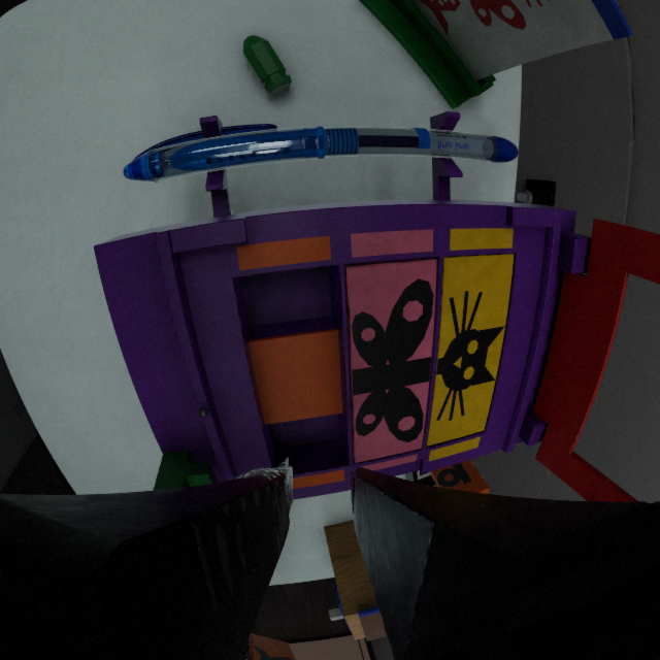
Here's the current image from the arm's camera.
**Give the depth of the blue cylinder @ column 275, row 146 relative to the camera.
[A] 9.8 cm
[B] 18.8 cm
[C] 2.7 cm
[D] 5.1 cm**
[A]

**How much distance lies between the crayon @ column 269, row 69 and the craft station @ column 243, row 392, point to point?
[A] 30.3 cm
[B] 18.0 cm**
[B]

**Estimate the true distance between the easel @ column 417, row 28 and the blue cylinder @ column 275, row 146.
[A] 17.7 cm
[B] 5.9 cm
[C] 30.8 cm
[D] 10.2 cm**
[A]

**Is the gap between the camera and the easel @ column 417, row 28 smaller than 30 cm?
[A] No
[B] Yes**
[B]

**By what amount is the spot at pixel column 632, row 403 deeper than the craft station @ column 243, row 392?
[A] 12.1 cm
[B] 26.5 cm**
[B]

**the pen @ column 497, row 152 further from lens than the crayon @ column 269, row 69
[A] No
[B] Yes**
[A]

